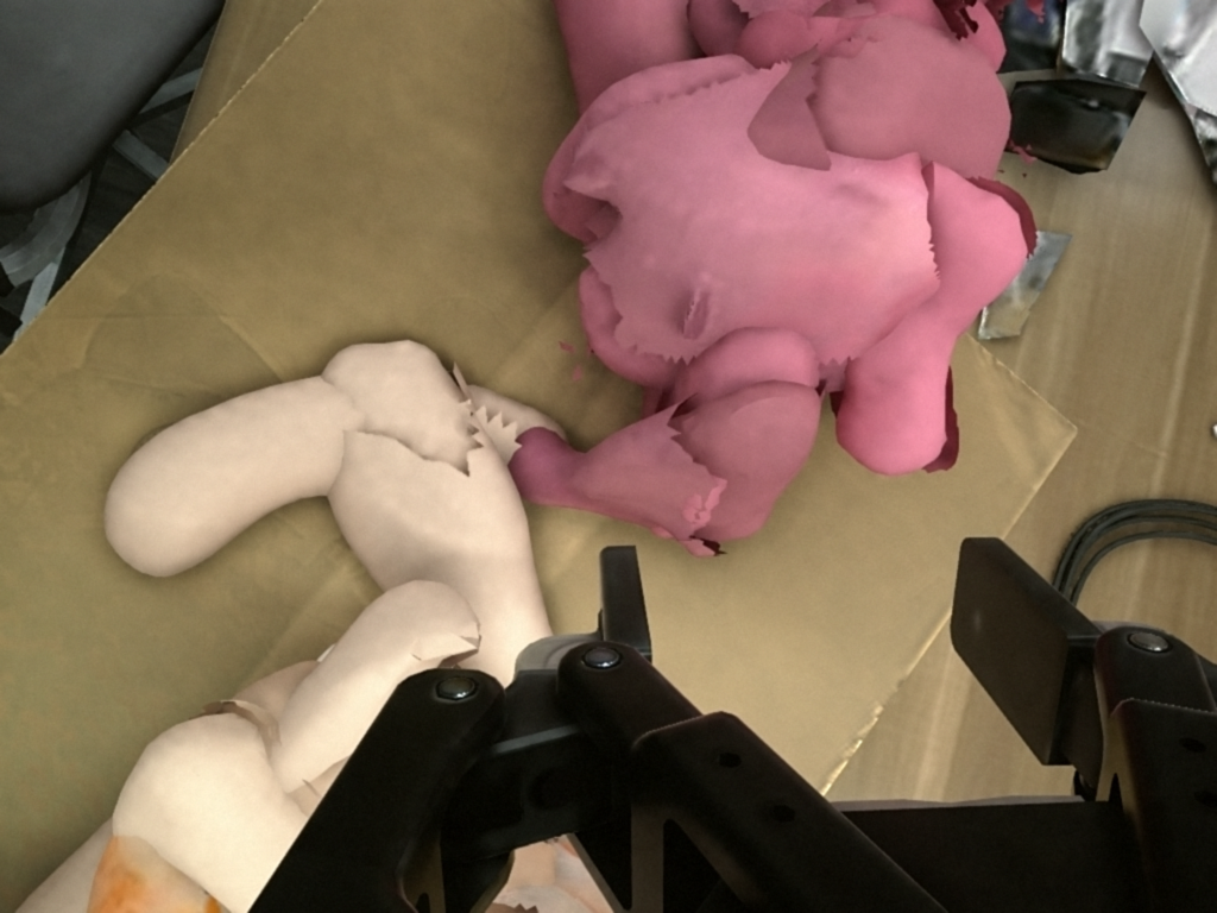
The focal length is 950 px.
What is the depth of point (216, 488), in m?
0.32
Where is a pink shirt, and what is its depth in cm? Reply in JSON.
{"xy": [713, 134], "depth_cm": 27.9}
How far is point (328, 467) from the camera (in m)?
0.33
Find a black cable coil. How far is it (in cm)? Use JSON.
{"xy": [1145, 505], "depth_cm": 67.8}
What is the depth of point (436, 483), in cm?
31.9
